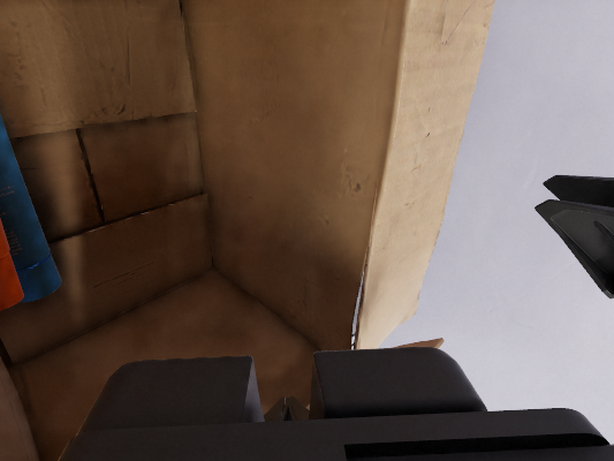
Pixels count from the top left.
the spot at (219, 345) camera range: 10 inches
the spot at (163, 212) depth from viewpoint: 11 inches
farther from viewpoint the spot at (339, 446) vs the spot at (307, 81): the spot at (307, 81)
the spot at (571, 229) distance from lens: 11 inches
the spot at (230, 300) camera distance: 12 inches
